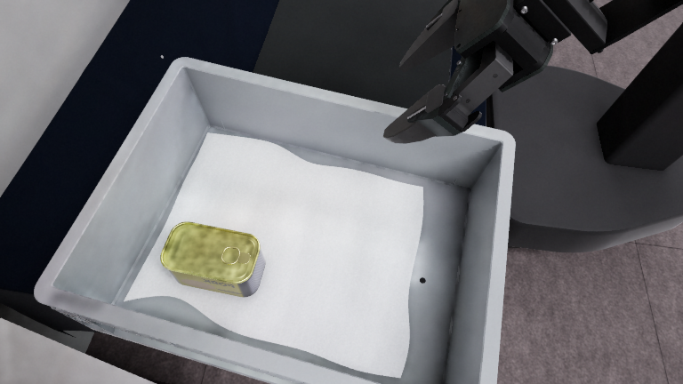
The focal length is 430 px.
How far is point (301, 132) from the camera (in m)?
0.55
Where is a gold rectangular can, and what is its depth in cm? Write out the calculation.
Location: (195, 249)
Endpoints: (162, 248), (263, 269)
Size in pixels = sqrt((263 - 162)^2 + (269 - 248)^2) = 103 px
Real size ≈ 10.7 cm
Distance = focal length * real size / size in pixels = 430 * 10.7 / 103 = 44.7 cm
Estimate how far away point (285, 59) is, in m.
0.67
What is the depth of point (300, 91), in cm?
48.7
